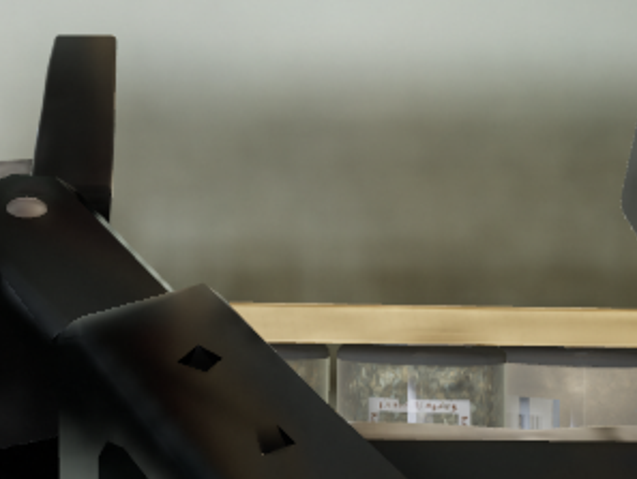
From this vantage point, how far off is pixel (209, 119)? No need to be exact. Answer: 18 inches
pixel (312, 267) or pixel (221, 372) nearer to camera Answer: pixel (221, 372)
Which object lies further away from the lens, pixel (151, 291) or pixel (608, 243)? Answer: pixel (608, 243)
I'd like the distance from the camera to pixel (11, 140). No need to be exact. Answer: 17 inches
